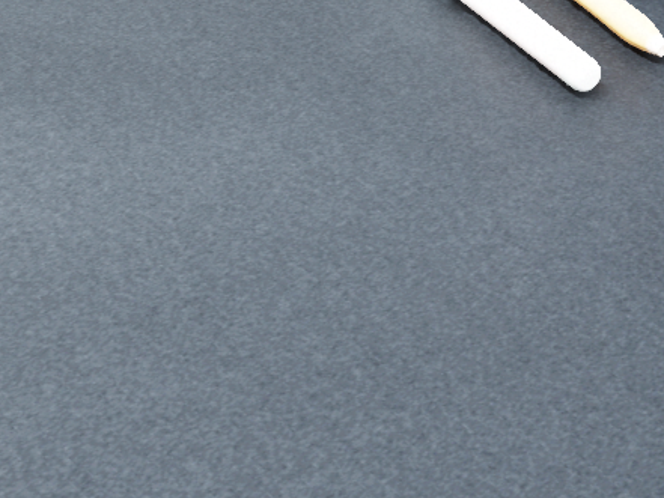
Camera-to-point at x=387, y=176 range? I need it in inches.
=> ~22.5 in.
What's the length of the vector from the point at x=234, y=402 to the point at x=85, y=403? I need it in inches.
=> ~1.5 in.
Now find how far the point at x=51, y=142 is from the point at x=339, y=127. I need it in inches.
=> ~3.4 in.
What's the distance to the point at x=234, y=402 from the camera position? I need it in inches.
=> ~19.6 in.
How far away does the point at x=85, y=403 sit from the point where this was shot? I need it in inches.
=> ~19.5 in.
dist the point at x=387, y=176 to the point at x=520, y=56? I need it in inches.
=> ~3.1 in.
